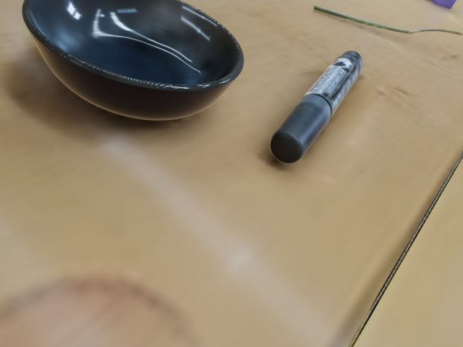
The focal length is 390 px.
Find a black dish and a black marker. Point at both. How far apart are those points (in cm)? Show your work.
Black dish: at (129, 33), depth ≈ 20.0 cm
Black marker: at (335, 84), depth ≈ 21.6 cm
Gap in the image plane ≈ 11.2 cm
Depth gap = 21.6 - 20.0 = 1.6 cm
Straight-line distance = sqrt(gap in the image plane^2 + depth gap^2) = sqrt(11.2^2 + 1.6^2) = 11.3 cm
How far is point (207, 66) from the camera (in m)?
0.198
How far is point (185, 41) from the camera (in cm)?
20.6
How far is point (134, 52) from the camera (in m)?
0.193
